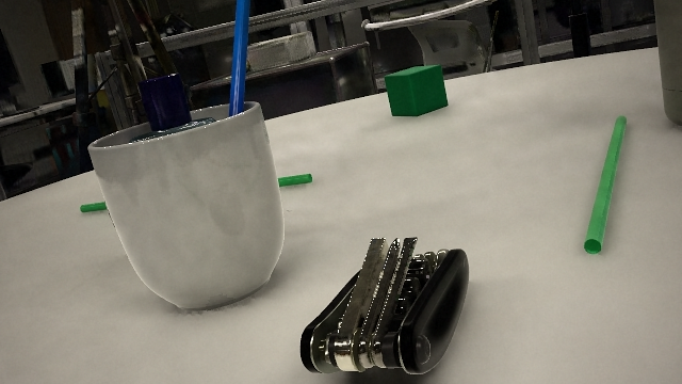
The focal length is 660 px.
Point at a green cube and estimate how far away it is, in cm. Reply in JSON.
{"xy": [428, 86], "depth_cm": 76.2}
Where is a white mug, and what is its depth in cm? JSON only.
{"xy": [230, 210], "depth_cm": 32.7}
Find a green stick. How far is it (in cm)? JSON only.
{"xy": [612, 161], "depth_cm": 41.7}
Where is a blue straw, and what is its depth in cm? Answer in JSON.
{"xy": [242, 53], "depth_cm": 37.8}
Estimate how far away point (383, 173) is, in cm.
54.8
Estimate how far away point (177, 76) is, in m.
0.35
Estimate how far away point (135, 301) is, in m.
0.39
